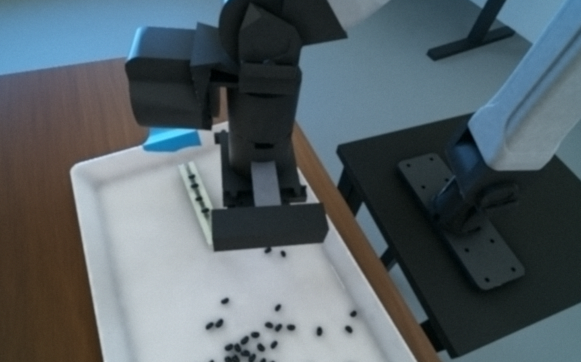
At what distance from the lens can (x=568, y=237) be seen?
46.6cm

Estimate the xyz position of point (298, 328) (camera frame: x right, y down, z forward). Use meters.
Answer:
(0.008, 0.158, 0.360)

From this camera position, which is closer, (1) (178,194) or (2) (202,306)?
(2) (202,306)

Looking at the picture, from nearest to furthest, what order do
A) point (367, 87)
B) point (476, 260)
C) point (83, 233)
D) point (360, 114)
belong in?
point (83, 233) → point (476, 260) → point (360, 114) → point (367, 87)

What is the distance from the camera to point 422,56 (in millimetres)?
1940

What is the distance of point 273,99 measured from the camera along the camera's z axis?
0.788 ft

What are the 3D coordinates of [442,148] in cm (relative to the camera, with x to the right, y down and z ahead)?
(24.1, -5.1, 54.5)

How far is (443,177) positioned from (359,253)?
0.177 metres

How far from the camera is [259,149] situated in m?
0.282

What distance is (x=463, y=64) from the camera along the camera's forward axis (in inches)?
75.91

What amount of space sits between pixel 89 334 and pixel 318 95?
1.502m

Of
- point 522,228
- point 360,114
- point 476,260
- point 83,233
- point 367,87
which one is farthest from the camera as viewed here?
point 367,87

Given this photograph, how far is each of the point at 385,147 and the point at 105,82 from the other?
46.6 centimetres

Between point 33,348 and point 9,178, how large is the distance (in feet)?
0.761

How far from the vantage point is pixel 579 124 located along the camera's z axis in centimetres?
170.5

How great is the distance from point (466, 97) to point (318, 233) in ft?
5.894

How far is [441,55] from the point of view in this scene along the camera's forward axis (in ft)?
6.269

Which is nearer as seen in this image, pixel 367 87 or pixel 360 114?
pixel 360 114

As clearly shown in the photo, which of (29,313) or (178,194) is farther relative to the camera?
(178,194)

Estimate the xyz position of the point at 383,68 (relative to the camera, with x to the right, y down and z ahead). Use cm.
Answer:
(49.8, -60.5, 185.3)

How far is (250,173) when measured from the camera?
1.015ft

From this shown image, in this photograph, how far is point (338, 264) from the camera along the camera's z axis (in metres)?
0.395

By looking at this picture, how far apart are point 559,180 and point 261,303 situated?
0.486 meters
